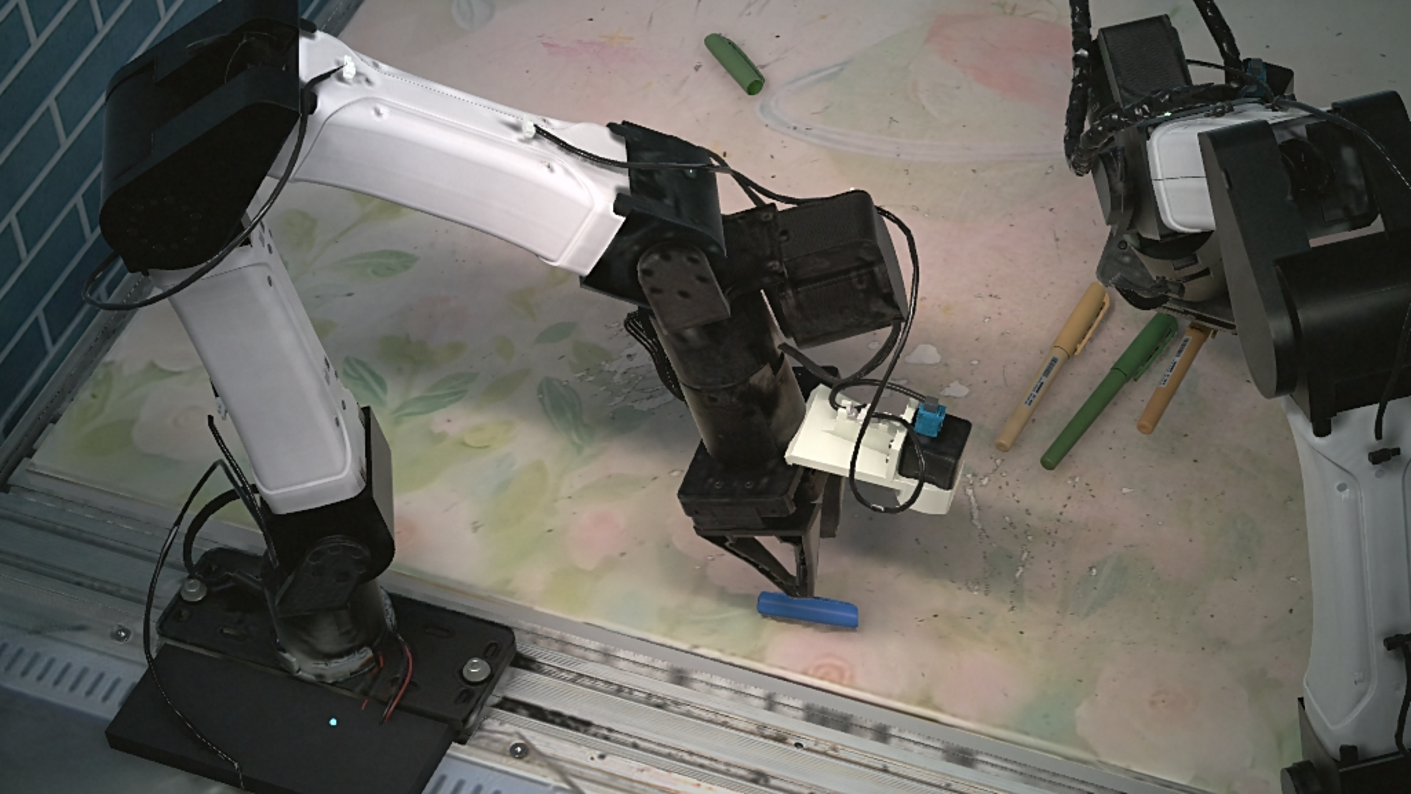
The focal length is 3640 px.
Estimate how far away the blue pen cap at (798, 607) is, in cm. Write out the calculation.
True span ≈ 5.8 cm
Endpoints: (758, 601), (858, 616)
Apparent span = √((858 − 758)² + (616 − 601)²) = 101 px
Depth = focal length × true span ÷ apparent span = 3640 × 5.8 ÷ 101 = 209.0 cm
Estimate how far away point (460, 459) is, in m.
2.160
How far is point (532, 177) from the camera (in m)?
1.781
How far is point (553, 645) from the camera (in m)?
2.088
